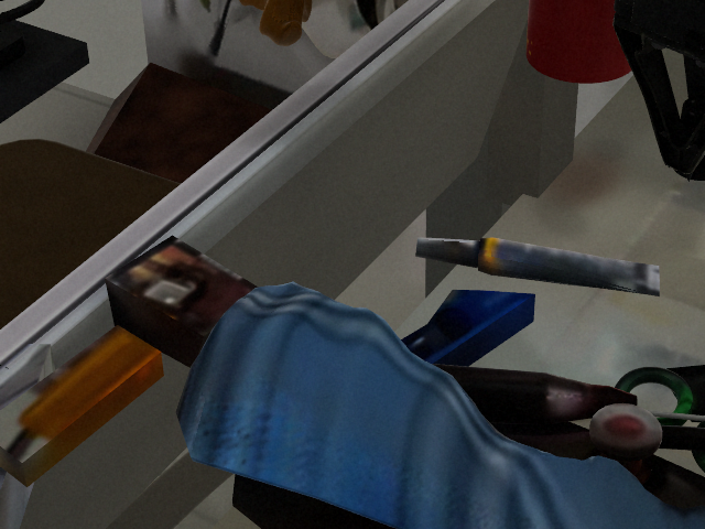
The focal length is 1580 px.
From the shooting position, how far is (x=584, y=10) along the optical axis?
75.4 cm

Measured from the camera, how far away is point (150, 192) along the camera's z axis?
1.300 metres

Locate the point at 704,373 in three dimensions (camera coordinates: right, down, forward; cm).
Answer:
(13.2, 4.1, 59.4)

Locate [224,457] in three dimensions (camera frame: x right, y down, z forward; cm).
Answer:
(-4.3, 6.4, 52.5)

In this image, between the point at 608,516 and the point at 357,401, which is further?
the point at 357,401

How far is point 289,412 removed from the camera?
525mm

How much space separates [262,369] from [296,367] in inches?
0.46

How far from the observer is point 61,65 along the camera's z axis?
79.8cm

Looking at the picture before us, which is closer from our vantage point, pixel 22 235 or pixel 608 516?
pixel 608 516

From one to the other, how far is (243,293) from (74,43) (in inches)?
9.87

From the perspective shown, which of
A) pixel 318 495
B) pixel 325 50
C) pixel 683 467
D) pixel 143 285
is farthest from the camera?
pixel 325 50

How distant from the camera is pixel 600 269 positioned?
62.7 centimetres

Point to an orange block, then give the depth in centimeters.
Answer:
[99,390], 58.4 centimeters

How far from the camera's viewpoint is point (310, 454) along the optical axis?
51.8 centimetres

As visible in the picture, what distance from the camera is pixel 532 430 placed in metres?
0.575

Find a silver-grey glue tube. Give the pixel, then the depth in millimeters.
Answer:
(621,273), 628 millimeters

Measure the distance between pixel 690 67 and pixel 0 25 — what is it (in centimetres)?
34.9

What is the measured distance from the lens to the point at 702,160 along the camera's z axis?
681 mm

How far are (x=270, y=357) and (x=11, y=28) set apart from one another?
34.1 centimetres
